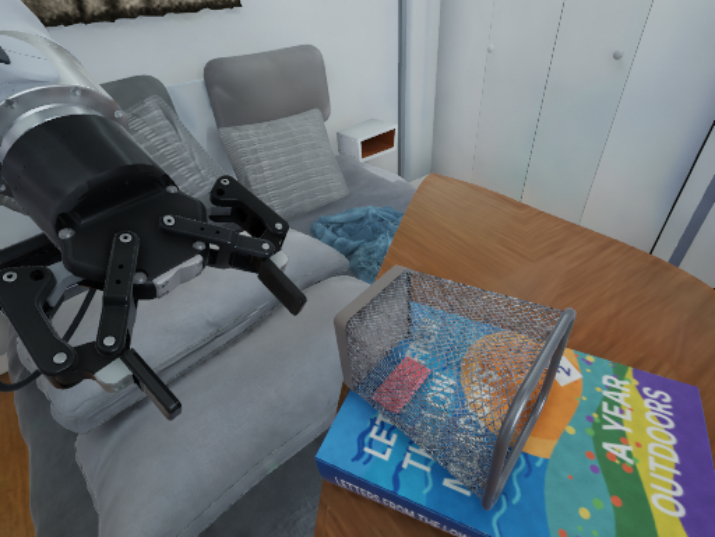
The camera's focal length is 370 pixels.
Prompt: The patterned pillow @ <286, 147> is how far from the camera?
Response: 61.4 inches

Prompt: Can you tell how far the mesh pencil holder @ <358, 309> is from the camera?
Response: 9.7 inches

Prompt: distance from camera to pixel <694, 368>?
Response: 13.4 inches

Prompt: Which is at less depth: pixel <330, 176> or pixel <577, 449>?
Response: pixel <577, 449>

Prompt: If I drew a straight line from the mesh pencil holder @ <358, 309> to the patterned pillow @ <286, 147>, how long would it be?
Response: 56.9 inches

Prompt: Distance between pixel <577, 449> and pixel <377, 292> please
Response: 6.7 inches

